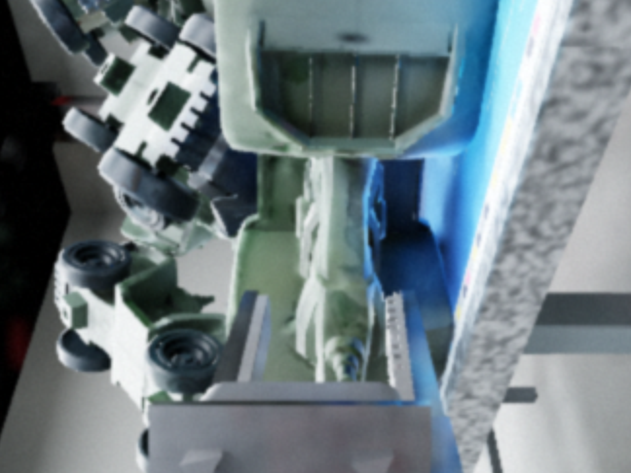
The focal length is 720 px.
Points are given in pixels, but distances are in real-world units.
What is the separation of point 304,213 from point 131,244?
0.276 m

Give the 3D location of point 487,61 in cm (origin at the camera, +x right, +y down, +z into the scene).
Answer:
(5.0, -5.1, 20.7)

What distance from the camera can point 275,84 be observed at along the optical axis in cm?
20.7

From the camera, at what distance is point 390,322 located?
0.567 feet

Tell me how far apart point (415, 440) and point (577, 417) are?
6.606 feet

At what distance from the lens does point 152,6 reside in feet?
1.680

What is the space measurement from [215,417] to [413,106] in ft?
0.516

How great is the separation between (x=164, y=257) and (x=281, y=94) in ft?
0.954

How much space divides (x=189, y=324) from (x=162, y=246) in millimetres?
92

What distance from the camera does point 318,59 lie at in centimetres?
20.4

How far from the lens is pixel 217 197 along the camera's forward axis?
300mm

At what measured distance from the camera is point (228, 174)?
0.952 ft

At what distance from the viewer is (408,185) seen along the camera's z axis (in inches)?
10.67

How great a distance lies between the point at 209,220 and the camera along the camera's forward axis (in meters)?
0.356

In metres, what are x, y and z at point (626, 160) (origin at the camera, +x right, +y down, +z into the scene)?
(0.722, -0.176, 1.639)

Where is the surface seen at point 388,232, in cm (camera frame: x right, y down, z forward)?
(2.9, -0.1, 28.0)

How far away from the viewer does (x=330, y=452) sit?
68mm
